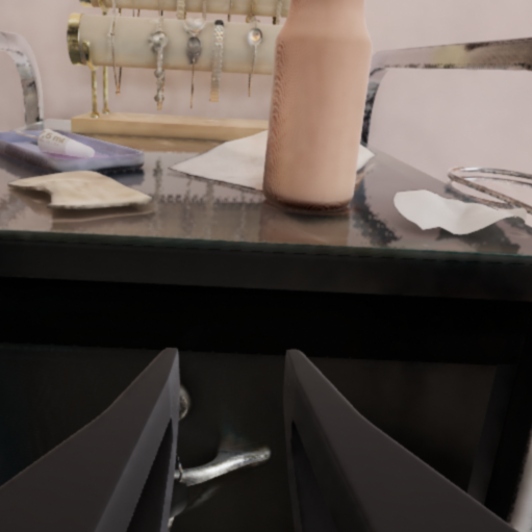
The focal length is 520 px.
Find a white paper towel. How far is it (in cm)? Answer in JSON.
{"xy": [227, 163], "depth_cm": 40.7}
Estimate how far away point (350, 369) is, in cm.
28.7
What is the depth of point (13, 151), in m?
0.405
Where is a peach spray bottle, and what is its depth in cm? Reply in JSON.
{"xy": [314, 134], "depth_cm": 29.0}
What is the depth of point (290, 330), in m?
0.276
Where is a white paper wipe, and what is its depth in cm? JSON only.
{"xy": [446, 214], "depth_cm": 28.2}
